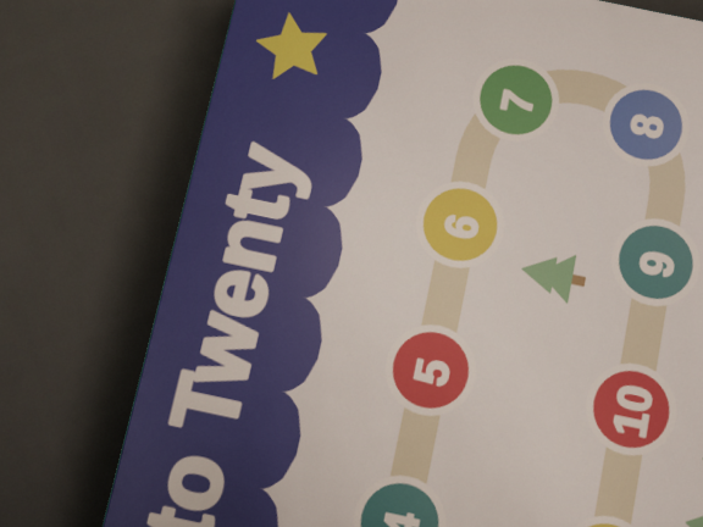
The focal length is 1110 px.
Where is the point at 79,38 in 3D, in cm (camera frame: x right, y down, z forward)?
(-6.2, -5.1, 25.7)

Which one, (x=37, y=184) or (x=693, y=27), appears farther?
(x=37, y=184)

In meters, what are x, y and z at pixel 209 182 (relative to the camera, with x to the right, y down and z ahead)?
(-0.027, -0.016, 0.215)

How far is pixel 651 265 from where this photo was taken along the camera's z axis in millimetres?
211

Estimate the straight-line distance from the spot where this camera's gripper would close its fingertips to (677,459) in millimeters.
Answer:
119

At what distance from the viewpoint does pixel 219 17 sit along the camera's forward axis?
0.843ft

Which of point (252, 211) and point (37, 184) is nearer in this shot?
point (252, 211)

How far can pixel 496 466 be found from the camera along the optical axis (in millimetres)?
204

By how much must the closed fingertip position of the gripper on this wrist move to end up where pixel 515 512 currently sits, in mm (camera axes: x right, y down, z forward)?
(26, 16, 103)

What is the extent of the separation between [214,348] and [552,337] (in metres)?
0.06

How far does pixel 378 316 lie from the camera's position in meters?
0.21

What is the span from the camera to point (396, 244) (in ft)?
0.70

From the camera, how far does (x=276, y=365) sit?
208 millimetres

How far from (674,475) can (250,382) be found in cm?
8.0

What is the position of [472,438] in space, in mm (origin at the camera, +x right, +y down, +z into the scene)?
(22, 32, 205)

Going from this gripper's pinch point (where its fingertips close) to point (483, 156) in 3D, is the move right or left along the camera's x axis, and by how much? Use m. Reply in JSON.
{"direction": "right", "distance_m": 0.022}

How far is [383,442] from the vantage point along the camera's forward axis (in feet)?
0.67

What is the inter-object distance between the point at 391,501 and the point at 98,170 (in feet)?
0.34

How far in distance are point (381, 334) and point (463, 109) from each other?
0.05 meters

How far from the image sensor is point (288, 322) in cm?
21.0

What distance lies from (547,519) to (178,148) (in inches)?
4.52

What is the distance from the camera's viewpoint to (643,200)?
213 mm

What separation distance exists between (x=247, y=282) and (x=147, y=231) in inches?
1.81
